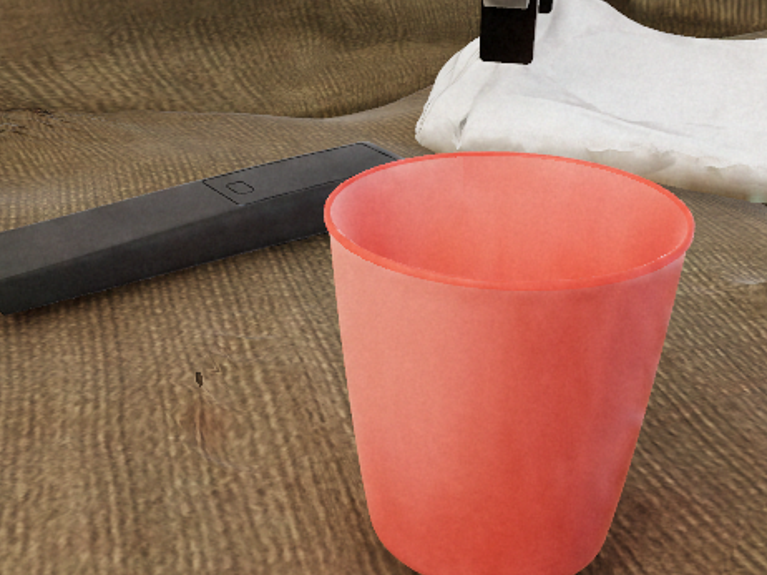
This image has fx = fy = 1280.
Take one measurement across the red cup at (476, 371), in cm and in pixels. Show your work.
Physical span ≈ 6.5 cm
Edges: (345, 371), (655, 371)
Span in pixels = 655 − 345 = 310 px
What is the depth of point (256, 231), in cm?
46.4
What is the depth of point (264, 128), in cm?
60.6
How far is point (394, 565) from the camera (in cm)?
29.9
